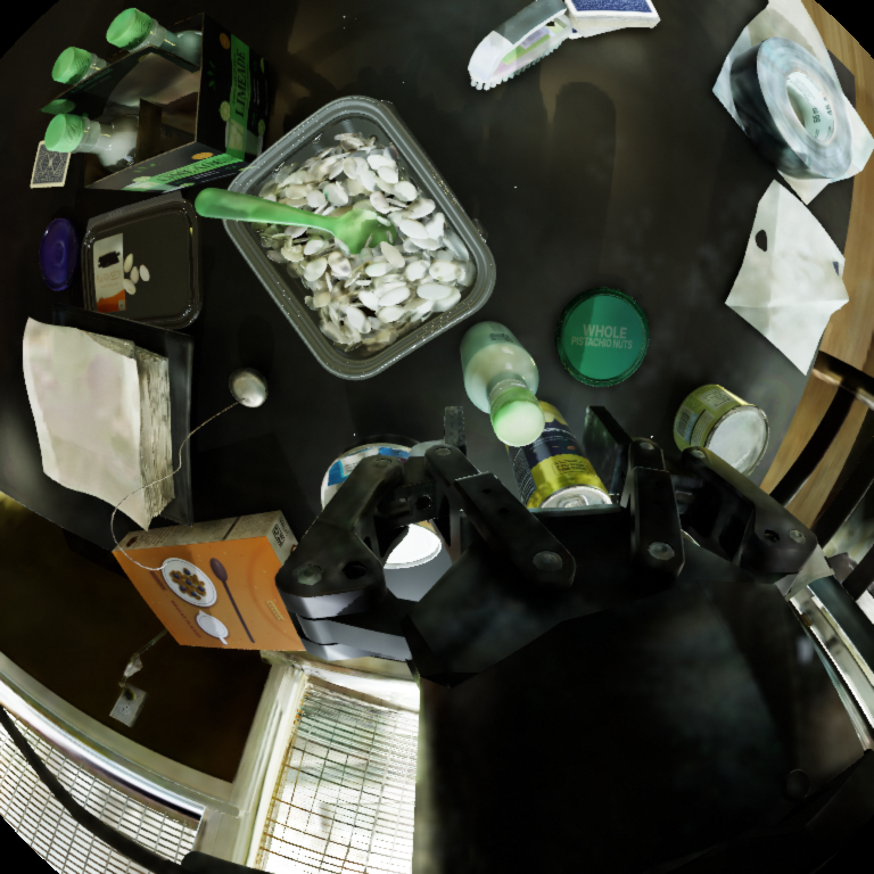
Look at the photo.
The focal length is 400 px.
How deep is the plastic container at column 294, row 288 relative to the fingertips, in the gripper's pointing direction in centimeters? No need to be exact. 13 cm
How deep is the shallow plastic container at column 173, row 303 relative to the fingertips, in the gripper's pointing direction in centimeters? No need to be exact. 17 cm
How deep is the white napkin at column 797, row 249 relative to the fingertips, in the gripper's pointing direction in centimeters? No need to be exact. 18 cm
How deep is the point at column 814, row 338 relative to the fingertips, in the gripper's pointing direction in centimeters? No need to be exact. 17 cm
